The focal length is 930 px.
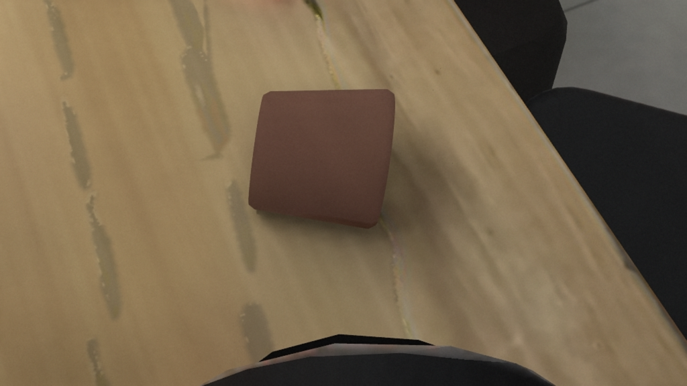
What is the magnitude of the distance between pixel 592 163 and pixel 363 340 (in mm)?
877

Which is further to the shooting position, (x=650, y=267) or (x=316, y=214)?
(x=650, y=267)

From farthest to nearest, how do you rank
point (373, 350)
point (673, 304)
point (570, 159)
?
point (570, 159) → point (673, 304) → point (373, 350)

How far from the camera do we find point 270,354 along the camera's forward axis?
0.465 ft

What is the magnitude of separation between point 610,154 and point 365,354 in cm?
90.7

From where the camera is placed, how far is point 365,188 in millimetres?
429

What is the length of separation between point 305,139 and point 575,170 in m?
0.60

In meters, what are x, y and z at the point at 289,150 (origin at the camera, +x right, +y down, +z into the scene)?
(-0.025, -0.020, 0.435)

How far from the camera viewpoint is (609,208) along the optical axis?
3.110 feet

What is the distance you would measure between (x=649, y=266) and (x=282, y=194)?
580 millimetres

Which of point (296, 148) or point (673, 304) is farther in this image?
point (673, 304)

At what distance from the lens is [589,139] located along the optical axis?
988 millimetres

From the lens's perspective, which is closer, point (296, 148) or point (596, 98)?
point (296, 148)

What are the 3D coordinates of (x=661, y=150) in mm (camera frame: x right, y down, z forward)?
(335, -45, 979)

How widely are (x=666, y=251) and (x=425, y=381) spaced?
0.87 metres

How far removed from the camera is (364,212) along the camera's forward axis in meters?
0.44

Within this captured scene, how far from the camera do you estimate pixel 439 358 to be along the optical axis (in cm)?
11.8

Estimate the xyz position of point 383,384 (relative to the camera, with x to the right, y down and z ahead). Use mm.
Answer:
(5, 23, 113)

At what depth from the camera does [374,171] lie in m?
0.43

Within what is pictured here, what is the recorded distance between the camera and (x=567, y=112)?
3.298 feet

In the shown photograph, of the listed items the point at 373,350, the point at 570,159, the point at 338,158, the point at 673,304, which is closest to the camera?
the point at 373,350

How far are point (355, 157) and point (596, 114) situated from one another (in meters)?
0.64

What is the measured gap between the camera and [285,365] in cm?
11.8
